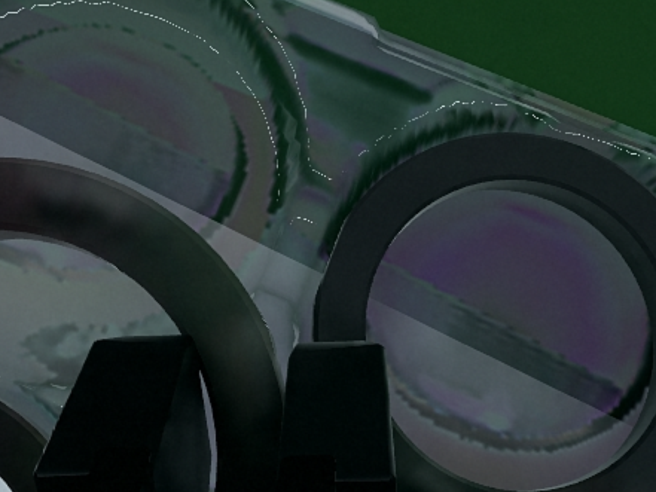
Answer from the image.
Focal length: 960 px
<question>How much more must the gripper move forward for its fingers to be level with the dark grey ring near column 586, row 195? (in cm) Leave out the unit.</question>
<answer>4.8</answer>
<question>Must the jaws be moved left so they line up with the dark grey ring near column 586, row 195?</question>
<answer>No</answer>
